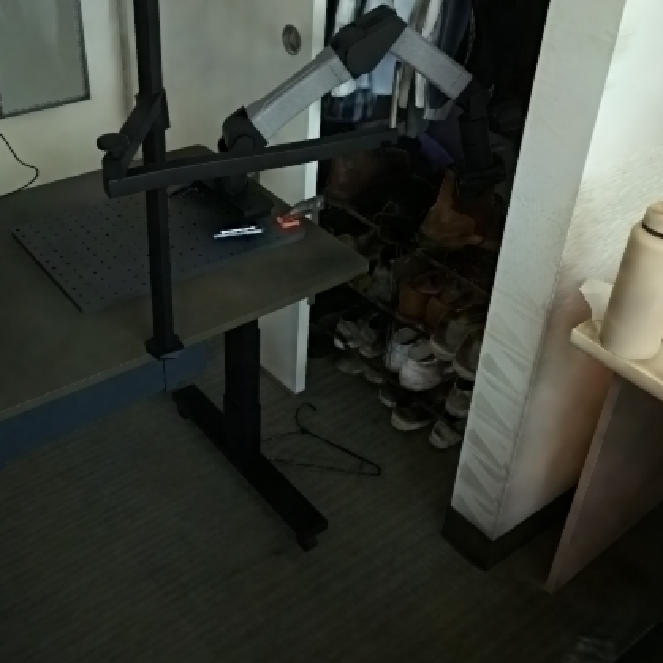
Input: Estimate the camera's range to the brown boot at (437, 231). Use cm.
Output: Roughly 186 centimetres.
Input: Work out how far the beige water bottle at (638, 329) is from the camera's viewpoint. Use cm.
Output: Roughly 133 centimetres.
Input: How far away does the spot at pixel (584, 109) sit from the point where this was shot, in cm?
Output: Roughly 136 centimetres.
